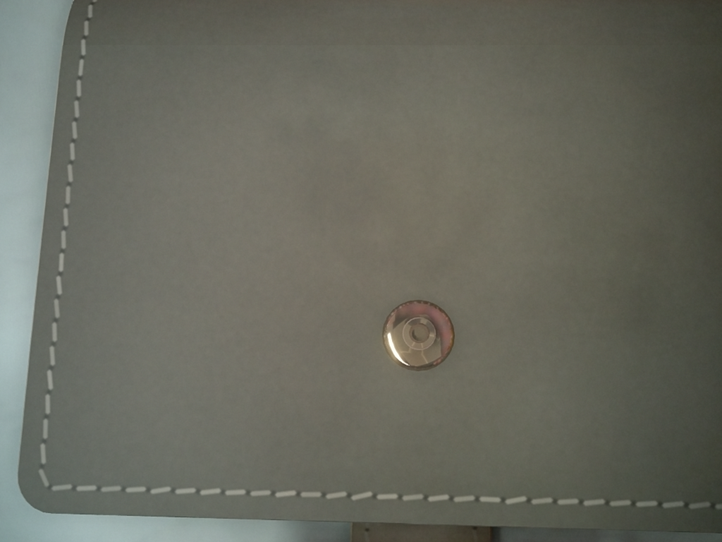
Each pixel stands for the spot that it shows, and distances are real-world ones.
* **d(the spot at pixel (312, 463), the spot at pixel (188, 288)):** 1.1 inches.
* **depth reading for the spot at pixel (415, 123):** 3.8 inches.
* **depth reading for the spot at pixel (36, 356):** 3.7 inches.
